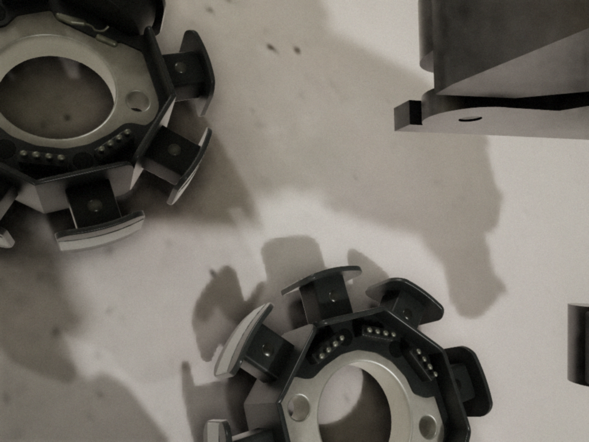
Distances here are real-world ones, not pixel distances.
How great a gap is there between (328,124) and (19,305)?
0.389 feet

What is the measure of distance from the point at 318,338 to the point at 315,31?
4.97 inches

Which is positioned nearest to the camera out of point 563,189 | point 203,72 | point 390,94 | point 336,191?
point 203,72

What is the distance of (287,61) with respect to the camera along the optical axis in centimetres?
18.4

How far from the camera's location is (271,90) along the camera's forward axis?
0.177 metres

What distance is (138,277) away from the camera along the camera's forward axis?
13.8cm

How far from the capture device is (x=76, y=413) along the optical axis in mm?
122

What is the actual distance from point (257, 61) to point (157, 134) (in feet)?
0.207

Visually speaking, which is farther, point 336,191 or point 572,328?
point 336,191

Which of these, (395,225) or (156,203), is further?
(395,225)

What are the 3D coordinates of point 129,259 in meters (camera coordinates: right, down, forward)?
(-0.048, 0.011, 0.139)

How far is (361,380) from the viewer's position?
0.511ft

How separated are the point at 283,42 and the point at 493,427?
0.534 feet

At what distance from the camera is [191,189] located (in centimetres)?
15.3

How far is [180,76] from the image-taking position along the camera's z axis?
0.457 ft

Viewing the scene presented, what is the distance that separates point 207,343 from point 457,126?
0.100 metres

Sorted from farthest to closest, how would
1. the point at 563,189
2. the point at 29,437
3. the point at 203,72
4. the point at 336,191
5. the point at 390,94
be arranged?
1. the point at 563,189
2. the point at 390,94
3. the point at 336,191
4. the point at 203,72
5. the point at 29,437

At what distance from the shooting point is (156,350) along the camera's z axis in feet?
0.439

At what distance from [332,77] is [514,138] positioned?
96mm

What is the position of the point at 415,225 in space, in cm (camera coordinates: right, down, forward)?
(4.7, 0.2, 18.4)

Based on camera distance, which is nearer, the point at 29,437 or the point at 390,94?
the point at 29,437

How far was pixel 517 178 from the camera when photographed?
21.6cm

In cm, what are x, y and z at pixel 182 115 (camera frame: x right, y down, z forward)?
(-3.8, -3.5, 15.9)
